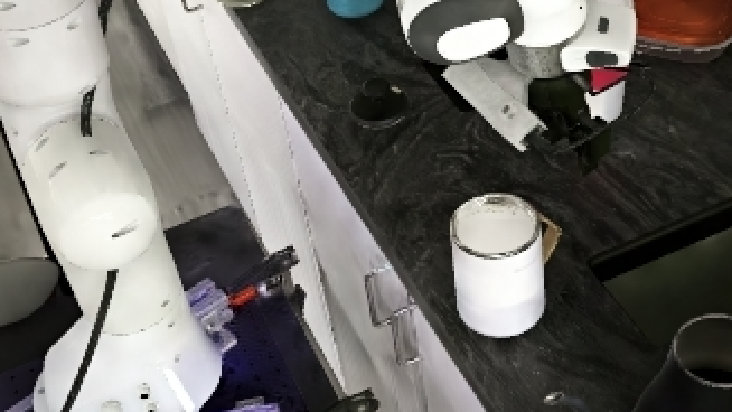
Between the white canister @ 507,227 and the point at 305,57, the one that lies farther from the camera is the point at 305,57.
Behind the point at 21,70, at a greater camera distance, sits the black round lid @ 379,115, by 0.54 m.
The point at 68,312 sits 1.58 m from the camera.
